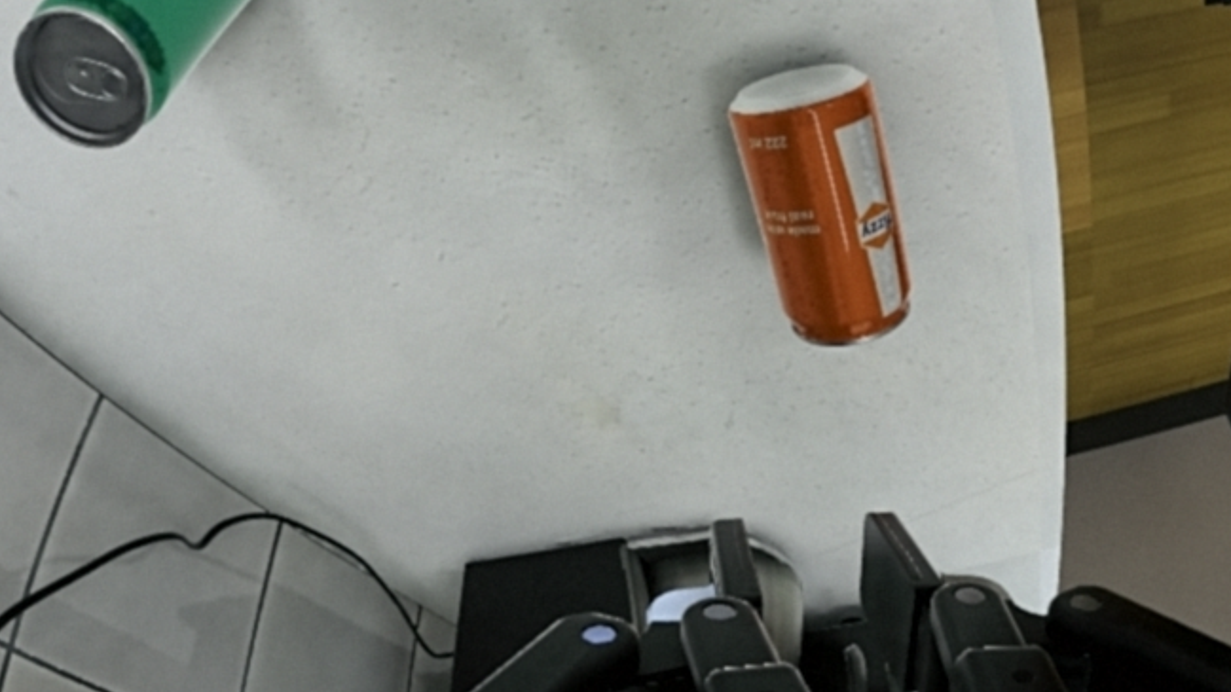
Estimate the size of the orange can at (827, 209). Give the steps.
Actual span ≈ 11.5 cm
Edges: (793, 70), (861, 342)
Span in pixels = √((861 - 793)² + (342 - 70)²) = 280 px
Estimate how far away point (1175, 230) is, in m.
1.44
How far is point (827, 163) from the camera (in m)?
0.28
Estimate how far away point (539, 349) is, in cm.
46.1
